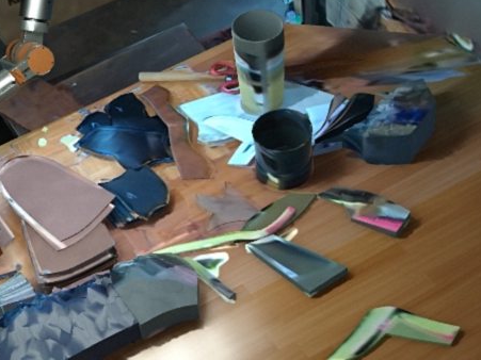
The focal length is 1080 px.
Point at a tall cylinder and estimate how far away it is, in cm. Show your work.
Position in the image: (260, 27)
Edges: (235, 63), (284, 59)
Size in pixels = sqrt((284 - 235)^2 + (63 - 59)^2) = 49 px
True size ≈ 11.5 cm
Distance from the camera = focal length * true size / size in pixels = 1080 * 11.5 / 49 = 253.5 cm
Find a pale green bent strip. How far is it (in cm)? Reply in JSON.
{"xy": [391, 326], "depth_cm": 218.4}
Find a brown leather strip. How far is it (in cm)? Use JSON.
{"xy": [165, 111], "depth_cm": 264.7}
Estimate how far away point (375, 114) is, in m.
2.515
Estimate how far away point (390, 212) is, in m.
2.363
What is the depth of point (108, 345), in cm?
218.3
